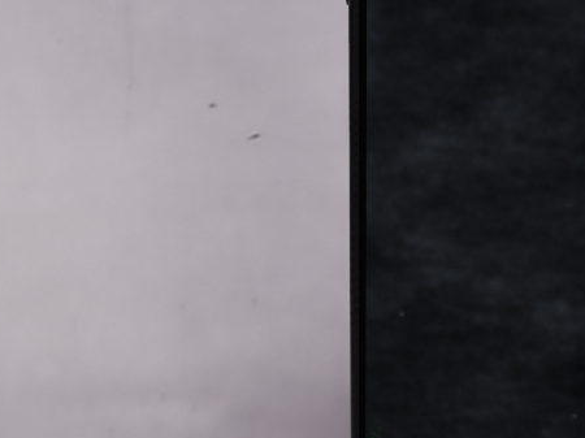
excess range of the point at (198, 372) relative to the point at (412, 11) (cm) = 13
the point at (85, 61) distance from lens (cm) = 31
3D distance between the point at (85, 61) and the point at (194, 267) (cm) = 6
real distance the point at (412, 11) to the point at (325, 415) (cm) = 13
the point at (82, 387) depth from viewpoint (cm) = 26
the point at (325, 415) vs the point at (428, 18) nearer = point at (428, 18)
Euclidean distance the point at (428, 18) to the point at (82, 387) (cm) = 15
